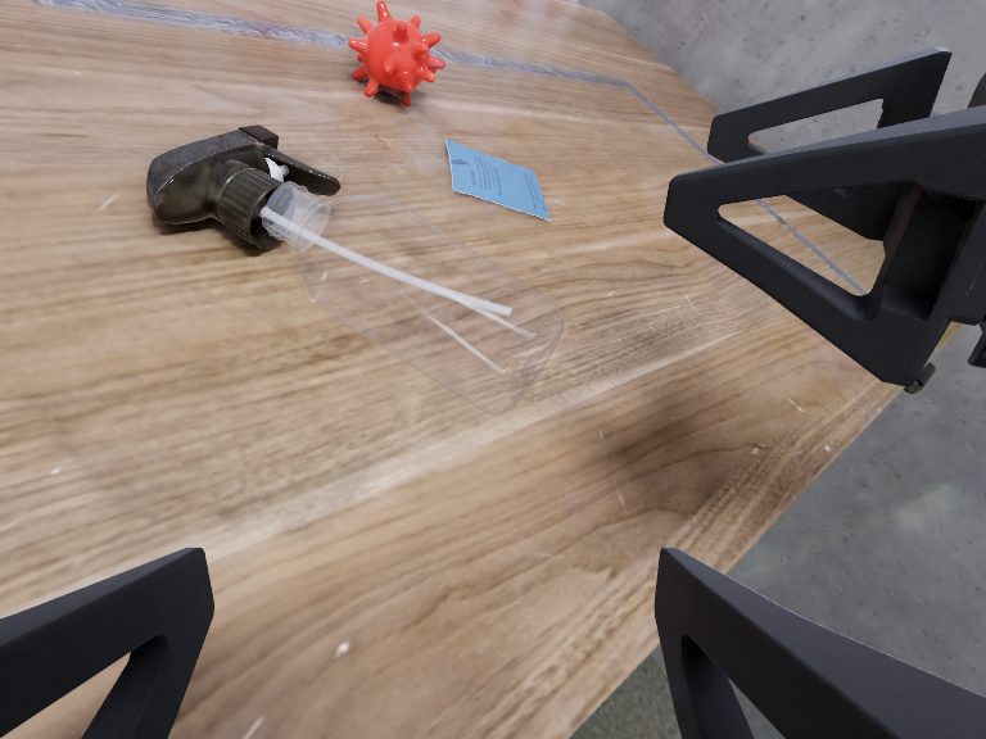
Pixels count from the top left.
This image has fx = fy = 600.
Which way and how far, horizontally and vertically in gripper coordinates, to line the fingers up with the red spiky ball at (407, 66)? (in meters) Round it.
0.05m left; 0.13m up
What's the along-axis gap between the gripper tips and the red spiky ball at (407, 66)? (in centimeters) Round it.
39cm
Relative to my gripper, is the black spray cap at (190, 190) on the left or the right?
Left
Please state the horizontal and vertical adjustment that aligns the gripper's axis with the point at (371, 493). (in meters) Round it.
0.04m left; 0.05m down
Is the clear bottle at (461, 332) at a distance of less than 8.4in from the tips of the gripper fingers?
Yes
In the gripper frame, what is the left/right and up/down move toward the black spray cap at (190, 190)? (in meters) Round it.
0.12m left; 0.06m up
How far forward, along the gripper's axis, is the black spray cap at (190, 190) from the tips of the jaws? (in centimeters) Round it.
19cm
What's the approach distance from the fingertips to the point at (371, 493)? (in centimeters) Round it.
12cm
